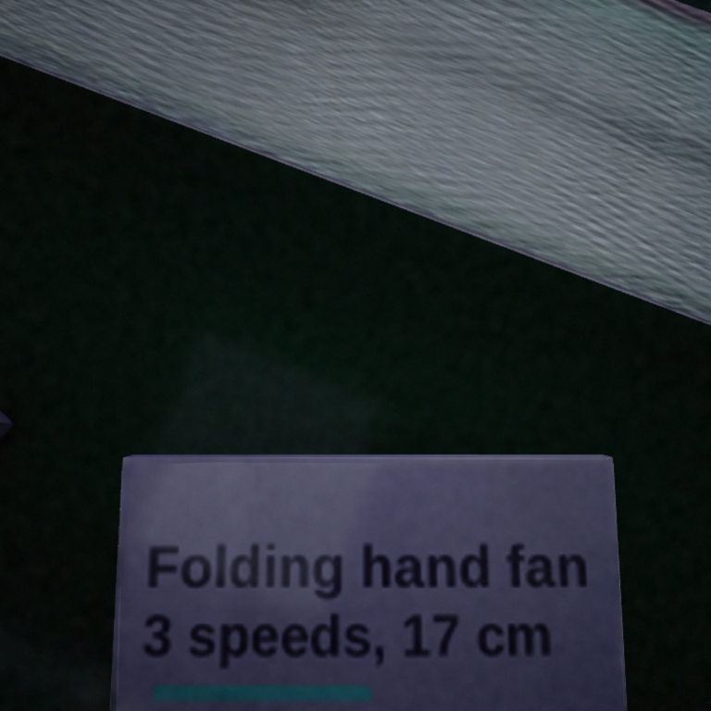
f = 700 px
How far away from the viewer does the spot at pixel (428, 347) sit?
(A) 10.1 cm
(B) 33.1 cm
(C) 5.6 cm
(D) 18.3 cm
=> (D)
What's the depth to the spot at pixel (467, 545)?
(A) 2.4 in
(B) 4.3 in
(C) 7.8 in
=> (B)
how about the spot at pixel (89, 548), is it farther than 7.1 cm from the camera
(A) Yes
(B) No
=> (A)
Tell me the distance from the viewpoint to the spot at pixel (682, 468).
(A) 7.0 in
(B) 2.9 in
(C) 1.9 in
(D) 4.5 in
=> (A)
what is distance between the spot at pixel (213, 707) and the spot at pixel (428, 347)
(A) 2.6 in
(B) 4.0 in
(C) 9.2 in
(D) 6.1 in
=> (B)
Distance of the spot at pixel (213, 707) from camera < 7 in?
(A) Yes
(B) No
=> (A)
